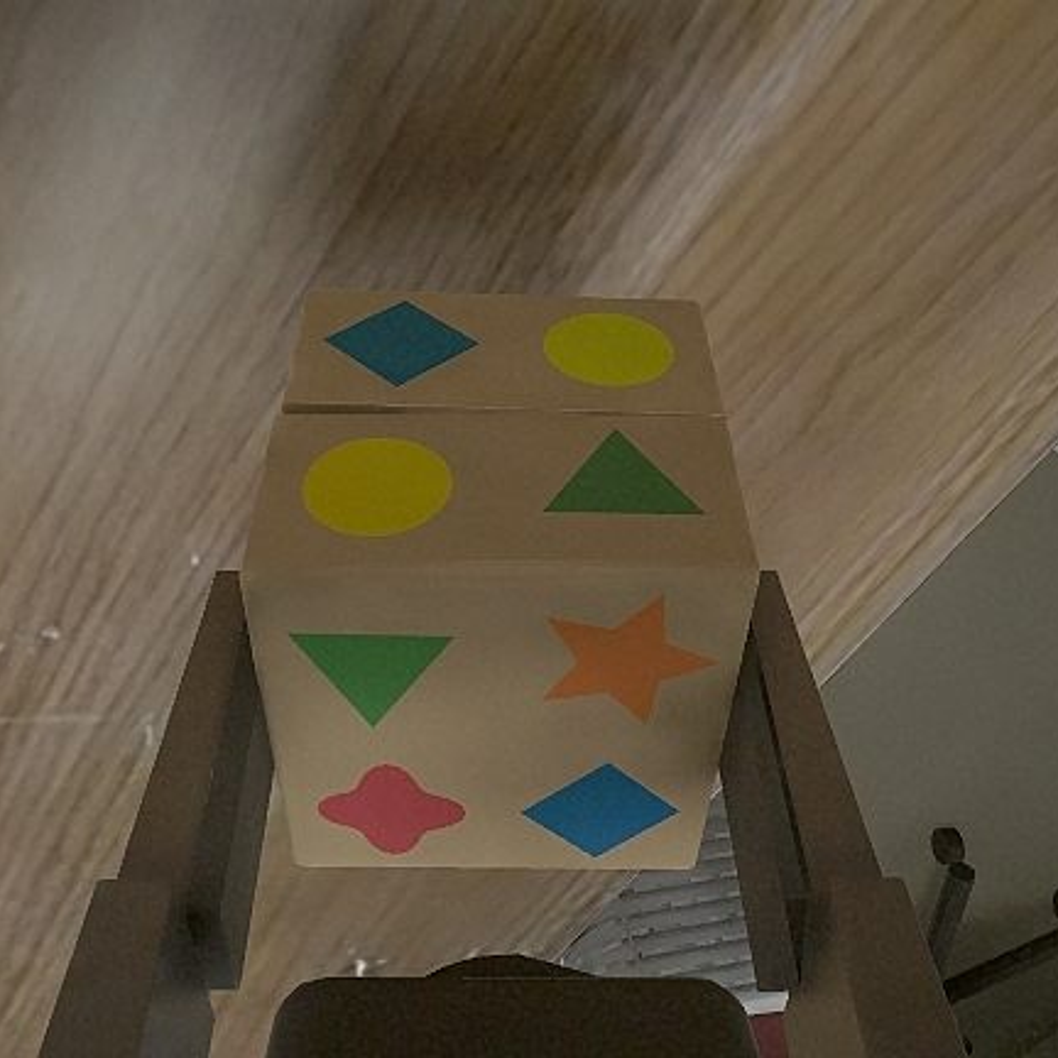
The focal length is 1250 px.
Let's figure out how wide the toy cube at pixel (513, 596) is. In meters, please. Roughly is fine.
0.05
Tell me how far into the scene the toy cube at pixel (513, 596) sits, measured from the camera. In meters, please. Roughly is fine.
0.12
